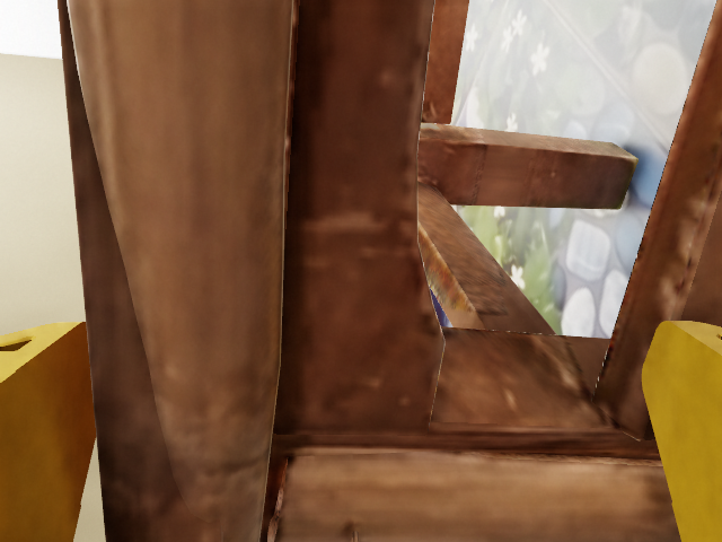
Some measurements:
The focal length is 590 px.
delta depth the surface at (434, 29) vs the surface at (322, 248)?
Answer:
199 mm
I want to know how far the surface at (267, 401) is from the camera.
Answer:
91 mm
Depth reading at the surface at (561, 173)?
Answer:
336 mm
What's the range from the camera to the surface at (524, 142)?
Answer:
329 mm
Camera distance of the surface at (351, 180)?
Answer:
87 mm
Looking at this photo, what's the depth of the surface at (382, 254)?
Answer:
95 mm
